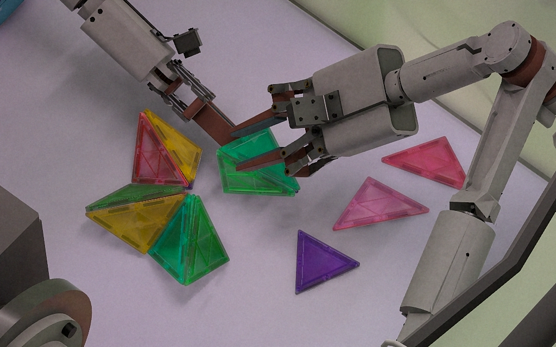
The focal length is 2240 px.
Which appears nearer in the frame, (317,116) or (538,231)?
(538,231)

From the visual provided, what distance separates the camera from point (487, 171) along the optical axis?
1.967m

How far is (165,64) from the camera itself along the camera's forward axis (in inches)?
86.92

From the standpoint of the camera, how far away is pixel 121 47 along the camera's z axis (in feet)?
7.196

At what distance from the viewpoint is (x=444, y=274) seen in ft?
6.282

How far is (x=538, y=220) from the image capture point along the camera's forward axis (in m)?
1.026

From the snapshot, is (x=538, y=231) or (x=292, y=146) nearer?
(x=538, y=231)

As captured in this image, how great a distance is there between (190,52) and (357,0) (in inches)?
7.93

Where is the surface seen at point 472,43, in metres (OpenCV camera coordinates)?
(0.174, -0.116, 2.003)

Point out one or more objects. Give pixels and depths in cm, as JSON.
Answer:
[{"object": "pink triangle tile", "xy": [150, 146], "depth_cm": 225.3}, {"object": "purple triangle tile", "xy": [318, 254], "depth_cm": 222.5}, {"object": "green triangle tile", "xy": [199, 262], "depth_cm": 218.4}]

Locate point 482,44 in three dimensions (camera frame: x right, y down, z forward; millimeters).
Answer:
(183, -115, 1996)

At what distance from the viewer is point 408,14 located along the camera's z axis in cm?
227.2

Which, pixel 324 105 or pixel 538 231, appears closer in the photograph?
pixel 538 231

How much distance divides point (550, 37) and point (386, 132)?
0.192m

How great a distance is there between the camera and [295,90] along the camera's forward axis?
2.164 m

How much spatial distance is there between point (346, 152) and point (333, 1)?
30.2cm

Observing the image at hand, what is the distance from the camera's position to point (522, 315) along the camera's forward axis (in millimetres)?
1143

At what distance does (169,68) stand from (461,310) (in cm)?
122.3
